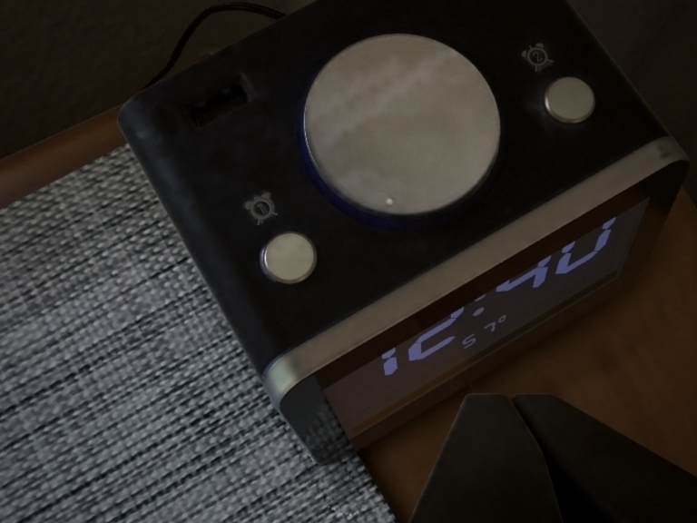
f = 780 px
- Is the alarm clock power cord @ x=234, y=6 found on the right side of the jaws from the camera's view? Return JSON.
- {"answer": false}
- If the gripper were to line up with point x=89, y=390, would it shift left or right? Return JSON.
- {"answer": "left"}
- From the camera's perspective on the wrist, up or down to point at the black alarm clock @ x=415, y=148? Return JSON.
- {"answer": "up"}
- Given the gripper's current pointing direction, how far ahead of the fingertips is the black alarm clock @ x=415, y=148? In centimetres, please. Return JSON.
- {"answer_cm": 8.3}
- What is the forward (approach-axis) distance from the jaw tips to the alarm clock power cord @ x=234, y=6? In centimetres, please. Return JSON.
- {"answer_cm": 18.0}
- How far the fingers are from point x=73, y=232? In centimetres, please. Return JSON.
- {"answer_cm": 16.7}
